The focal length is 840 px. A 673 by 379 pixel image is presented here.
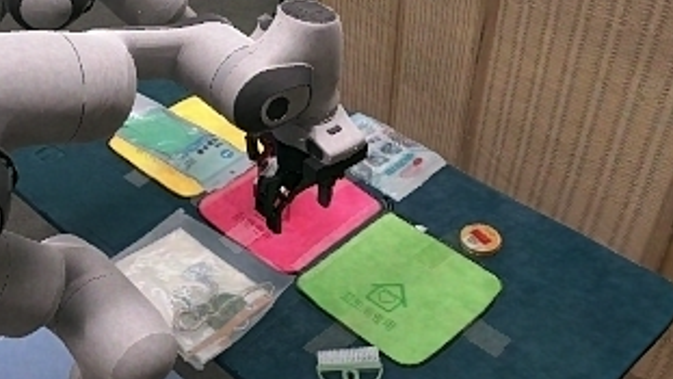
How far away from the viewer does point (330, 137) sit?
3.473 ft

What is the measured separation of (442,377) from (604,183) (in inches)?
29.91

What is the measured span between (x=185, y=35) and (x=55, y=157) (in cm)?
90.6

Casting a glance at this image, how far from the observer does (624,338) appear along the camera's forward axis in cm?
147.7

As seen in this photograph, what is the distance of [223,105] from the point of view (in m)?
0.974

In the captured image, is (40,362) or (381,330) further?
(381,330)

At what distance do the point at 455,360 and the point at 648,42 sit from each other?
765mm

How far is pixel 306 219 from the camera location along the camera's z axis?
1669mm

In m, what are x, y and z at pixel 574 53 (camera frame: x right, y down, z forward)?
(0.491, -0.281, 1.790)

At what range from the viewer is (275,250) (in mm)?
1599

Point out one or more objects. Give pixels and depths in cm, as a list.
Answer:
- light green brush [360,356]: 140.4 cm
- flat plastic packet [154,124]: 186.7 cm

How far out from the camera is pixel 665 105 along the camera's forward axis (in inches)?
69.54

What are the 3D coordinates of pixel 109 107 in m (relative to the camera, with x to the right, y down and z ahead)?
(-0.220, -0.079, 0.805)

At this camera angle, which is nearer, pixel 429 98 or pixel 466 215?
pixel 466 215

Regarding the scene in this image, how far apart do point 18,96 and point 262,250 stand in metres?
0.895

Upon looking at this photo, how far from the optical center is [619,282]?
1582mm

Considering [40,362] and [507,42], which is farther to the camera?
[507,42]

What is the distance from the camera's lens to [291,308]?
1.492 meters
